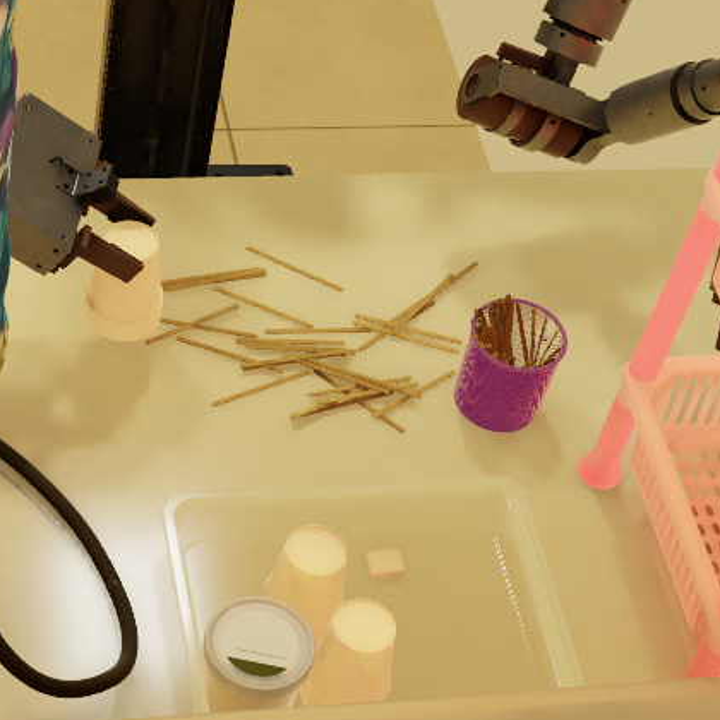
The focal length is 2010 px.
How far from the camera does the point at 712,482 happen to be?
72.18 inches

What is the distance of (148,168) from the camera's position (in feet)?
8.424

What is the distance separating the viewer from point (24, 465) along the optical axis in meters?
1.764

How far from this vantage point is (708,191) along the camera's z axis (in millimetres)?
1607

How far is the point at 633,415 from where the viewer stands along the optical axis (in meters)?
1.766

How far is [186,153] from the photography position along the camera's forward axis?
2588 millimetres

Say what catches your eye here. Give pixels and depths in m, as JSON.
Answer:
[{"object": "purple mesh cup", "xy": [518, 405], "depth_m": 1.878}, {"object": "black hose", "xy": [43, 684], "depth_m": 1.526}]
